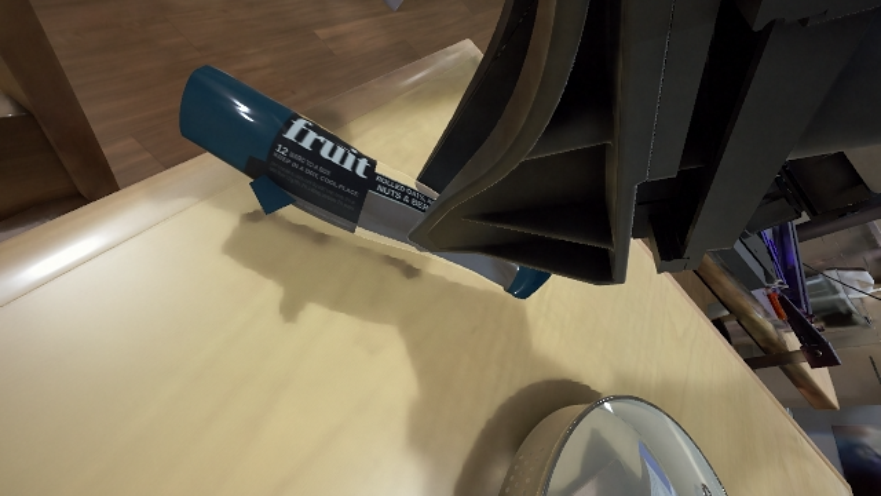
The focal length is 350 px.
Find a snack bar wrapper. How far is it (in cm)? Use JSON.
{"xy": [322, 172], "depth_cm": 12.5}
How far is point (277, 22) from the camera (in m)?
1.247
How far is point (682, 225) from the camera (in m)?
0.098
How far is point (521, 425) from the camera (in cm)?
20.7
